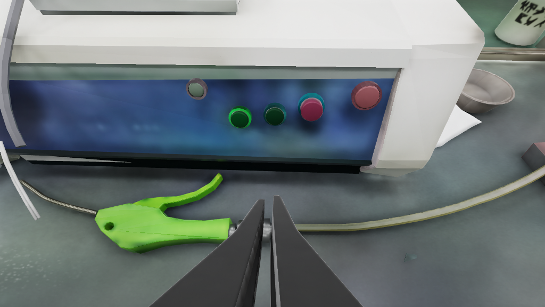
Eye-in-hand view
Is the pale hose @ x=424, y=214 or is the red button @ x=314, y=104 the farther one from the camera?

the pale hose

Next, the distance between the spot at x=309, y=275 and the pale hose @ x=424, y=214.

23.4 cm

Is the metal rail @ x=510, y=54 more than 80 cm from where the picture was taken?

no

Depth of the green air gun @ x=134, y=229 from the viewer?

23.3 cm

